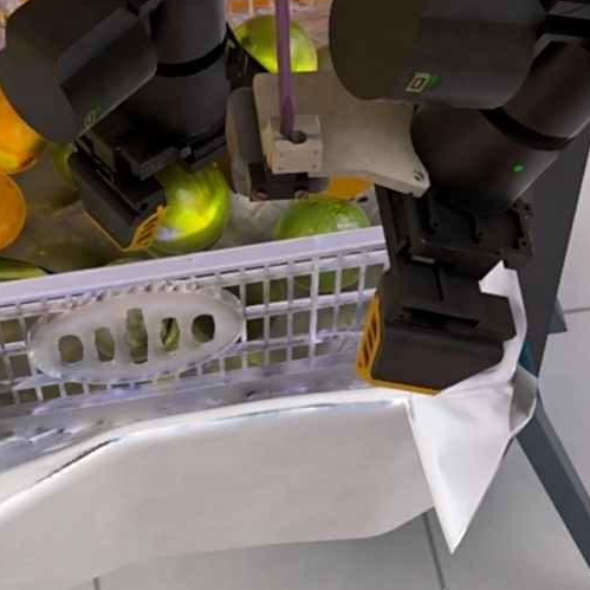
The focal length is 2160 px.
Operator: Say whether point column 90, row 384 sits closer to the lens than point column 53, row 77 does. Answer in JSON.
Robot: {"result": false}
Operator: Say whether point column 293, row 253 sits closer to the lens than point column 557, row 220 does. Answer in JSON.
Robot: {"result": true}
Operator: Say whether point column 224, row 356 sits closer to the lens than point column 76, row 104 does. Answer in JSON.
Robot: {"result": false}
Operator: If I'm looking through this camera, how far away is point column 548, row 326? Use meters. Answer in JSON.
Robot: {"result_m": 1.97}
